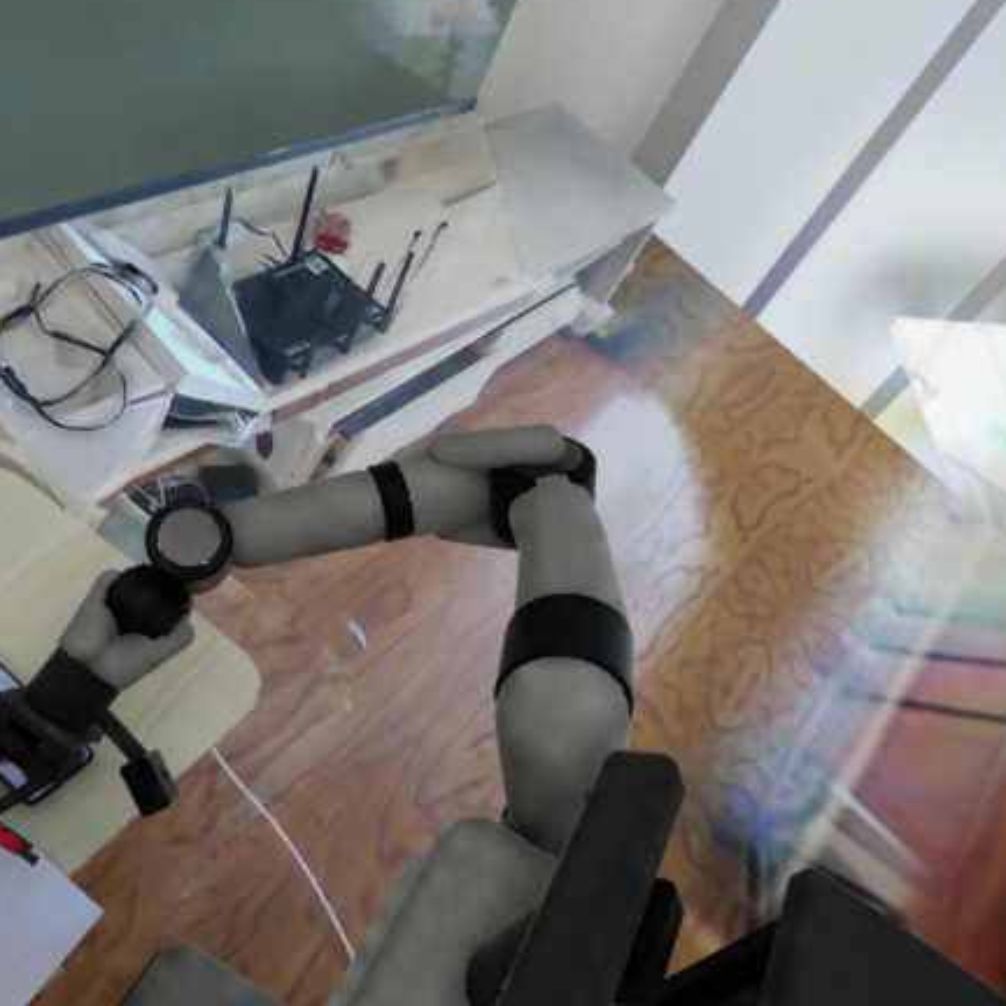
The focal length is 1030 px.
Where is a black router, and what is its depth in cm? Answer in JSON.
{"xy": [313, 317], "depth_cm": 168.7}
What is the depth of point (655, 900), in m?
0.493
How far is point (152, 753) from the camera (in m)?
0.772
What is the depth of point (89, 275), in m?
1.431
